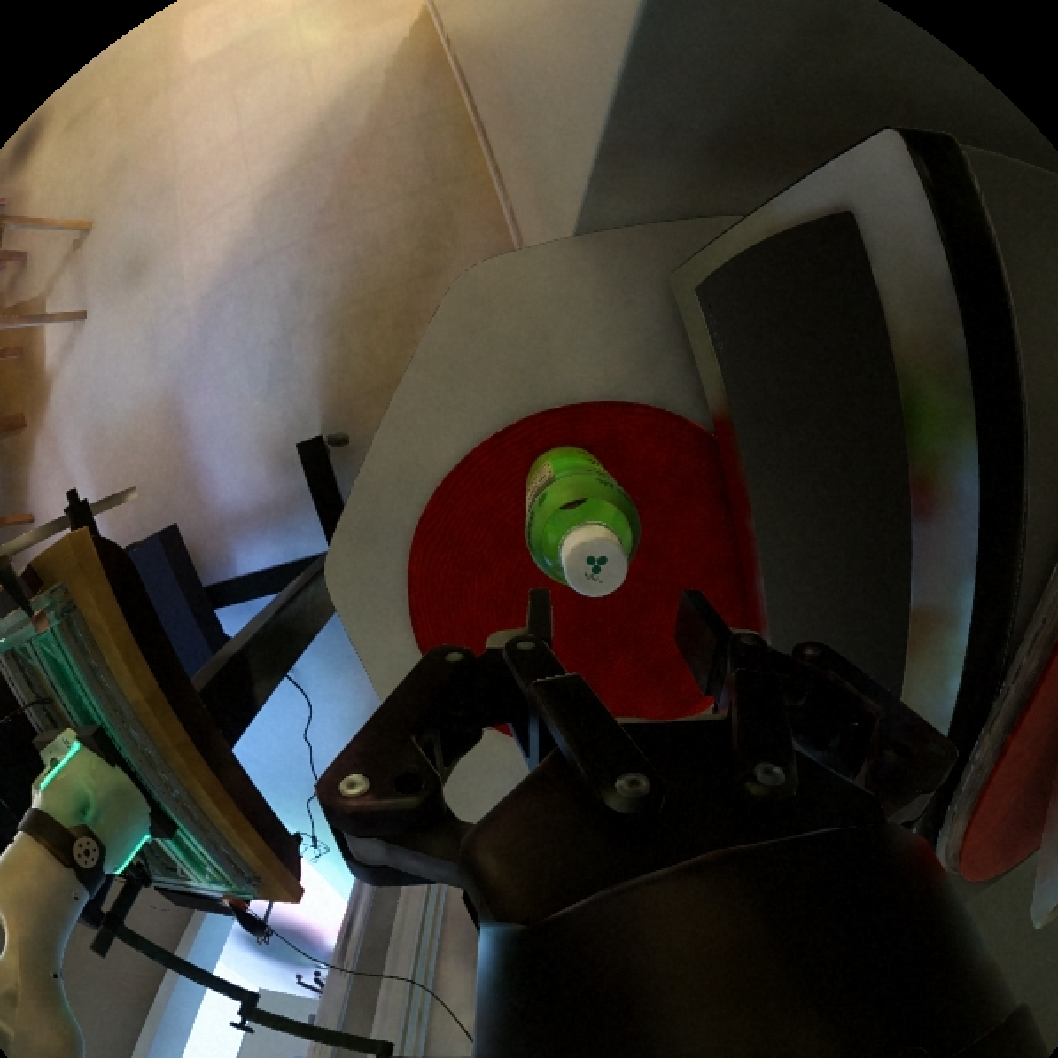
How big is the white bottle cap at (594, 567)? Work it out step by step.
True span ≈ 3.3 cm
Endpoints: (594, 526), (594, 597)
Span in the image = 597 - 526 = 71 px
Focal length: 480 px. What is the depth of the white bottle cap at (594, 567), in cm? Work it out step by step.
Depth = focal length × true span / span in the image = 480 × 3.3 / 71 = 22.3 cm
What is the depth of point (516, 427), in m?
0.385
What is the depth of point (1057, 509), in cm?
10.1
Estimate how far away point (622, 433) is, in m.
0.385
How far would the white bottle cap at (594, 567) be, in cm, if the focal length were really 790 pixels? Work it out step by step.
Depth = focal length × true span / span in the image = 790 × 3.3 / 71 = 36.7 cm
